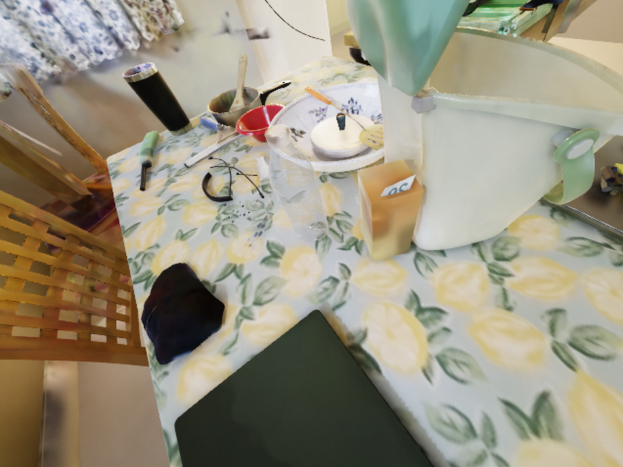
Prompt: Which sits in front relative to the camera, the black tumbler seen at (155, 88) or the black cloth seen at (179, 329)?
Response: The black cloth

Prompt: Which sits in front relative to the camera, the point at (49, 191) or the point at (521, 298)?
Response: The point at (521, 298)

Prompt: Which sits in front relative to the camera, the point at (609, 208) or the point at (78, 188)?
Response: The point at (609, 208)

Prompt: Which sits in front relative to the camera, the point at (69, 235) or the small orange box seen at (390, 203)?
Response: The small orange box seen at (390, 203)

Prompt: Which sits in front relative to the camera, the clear plastic bottle seen at (288, 172) or the point at (488, 99)?
Response: The point at (488, 99)

Prompt: What distance separates the point at (422, 446) from the camera?
Response: 20.9 centimetres

